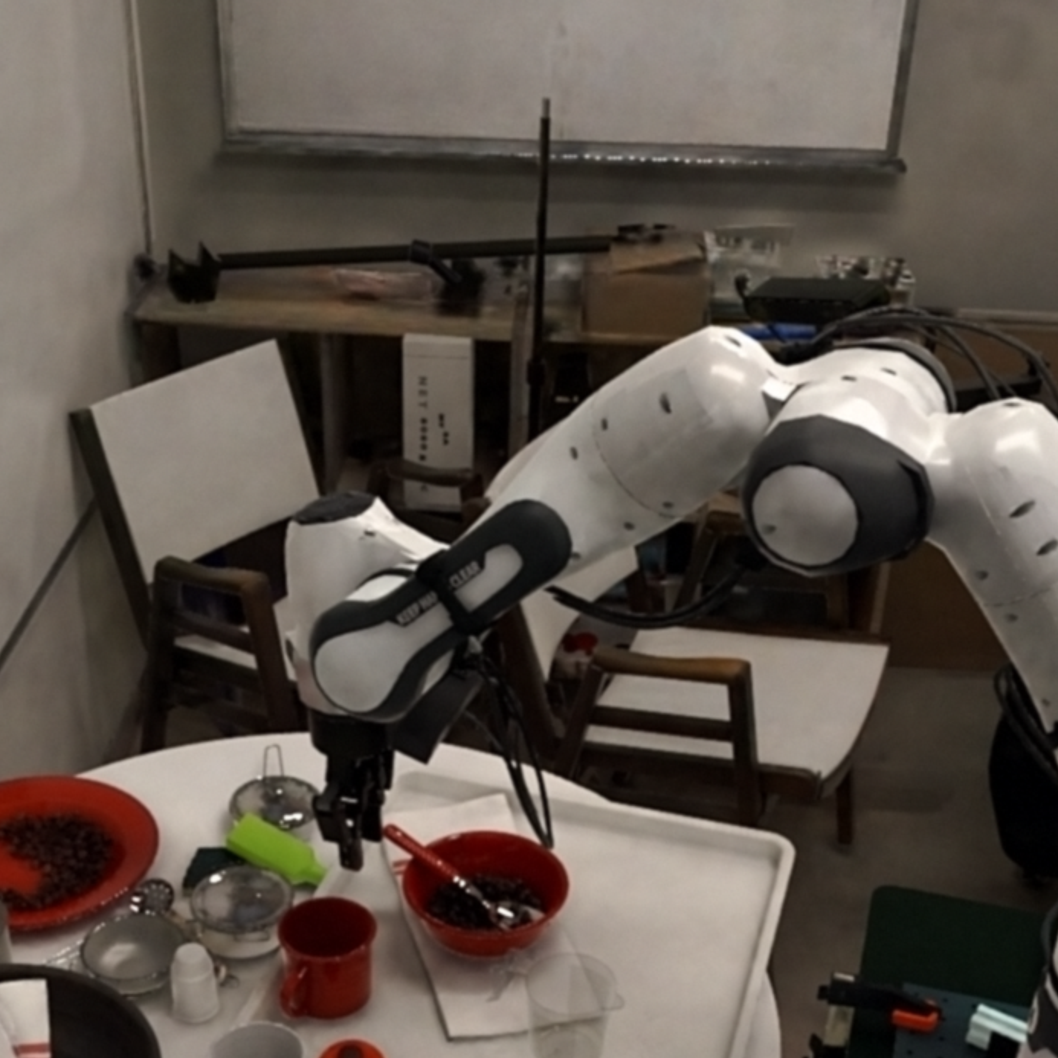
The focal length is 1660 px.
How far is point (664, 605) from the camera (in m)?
3.162
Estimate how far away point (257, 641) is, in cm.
249.9
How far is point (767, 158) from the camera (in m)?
3.009
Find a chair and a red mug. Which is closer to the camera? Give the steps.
Chair: pixel (246, 411), depth ~ 289.1 cm
Red mug: pixel (325, 990), depth ~ 150.7 cm
Comparison: 150.7 < 289.1
Answer: red mug
